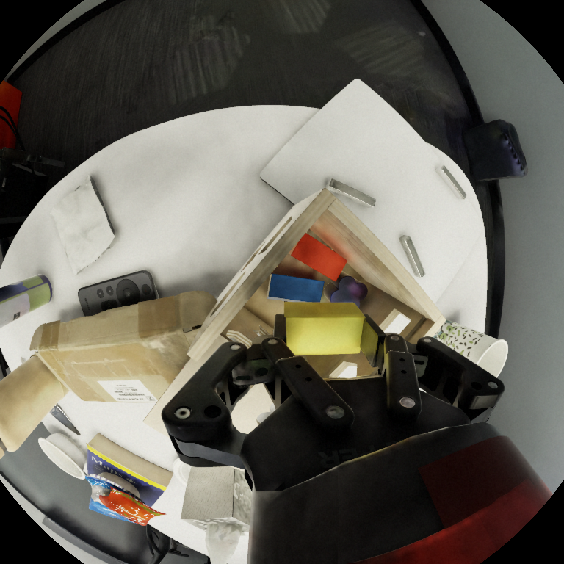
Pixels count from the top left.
(1) For this image, determine the depth of the long yellow block at (316, 322). (in inches)
Solution: About 6.0 inches.
(2) For this image, determine the depth of the white folded cloth at (96, 235). (in inches)
Solution: About 9.4 inches.
(3) For this image, determine the depth of the point at (233, 361). (in inches)
Solution: About 3.9 inches.
(4) For this image, determine the depth of the silver metal bar at (443, 170). (in inches)
Solution: About 9.6 inches.
